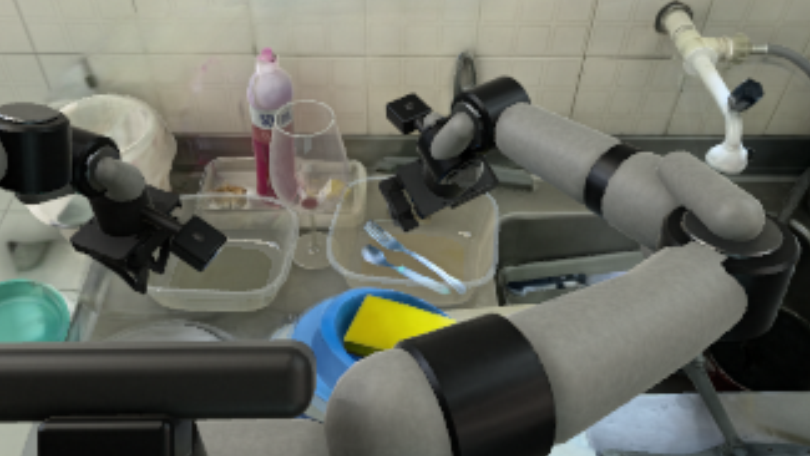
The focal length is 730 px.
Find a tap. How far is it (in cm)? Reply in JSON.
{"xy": [706, 48], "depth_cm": 92.5}
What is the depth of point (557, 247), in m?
1.20
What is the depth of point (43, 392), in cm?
32.5
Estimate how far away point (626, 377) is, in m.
0.41
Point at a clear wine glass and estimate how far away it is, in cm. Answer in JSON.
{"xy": [300, 148], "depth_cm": 89.3}
